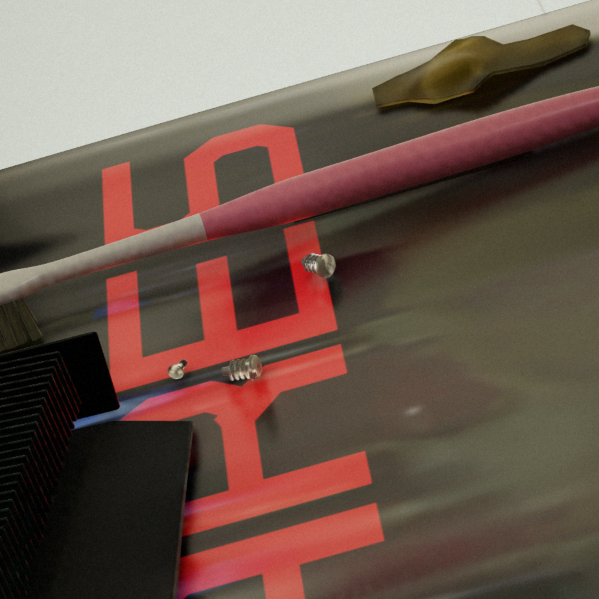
The 3D distance between the surface at (502, 66) and the yellow crumpled tape at (468, 57) comes to 0.4 inches.
The actual distance between the surface at (25, 456) and the small silver screw at (328, 264) is close to 4.5 inches.
The distance between the lens and the small silver screw at (328, 264) is 23.3 inches.
Looking through the camera, the yellow crumpled tape at (468, 57) is about 26.5 inches away.
Seen from the camera, the surface at (329, 275) lies at a depth of 23.3 inches.
Of the surface at (25, 542) and the surface at (563, 42), the more distant from the viewpoint is the surface at (563, 42).
